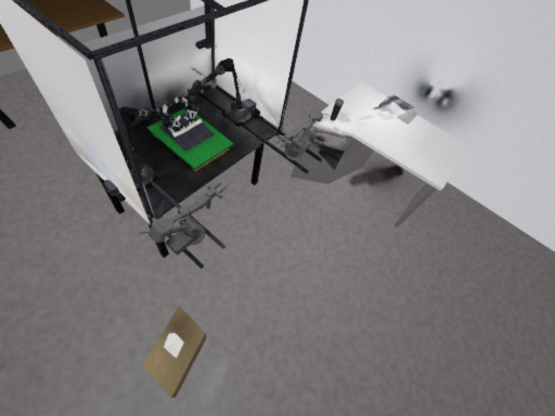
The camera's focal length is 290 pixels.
Question: What is the depth value of the garment at 192,140? Use a full sentence.
Answer: The distance from the camera to the garment at 192,140 is 2.08 m.

Question: Can you tell me whether the spot at 208,94 or the board at 208,155 is closer to the camera? Use a full sentence.
Answer: Out of the spot at 208,94 and the board at 208,155, closest to the camera is the board at 208,155.

Question: How far away does the spot at 199,145 sit from the point where this was shot? Use a full sentence.
Answer: The spot at 199,145 is at a depth of 2.08 m.

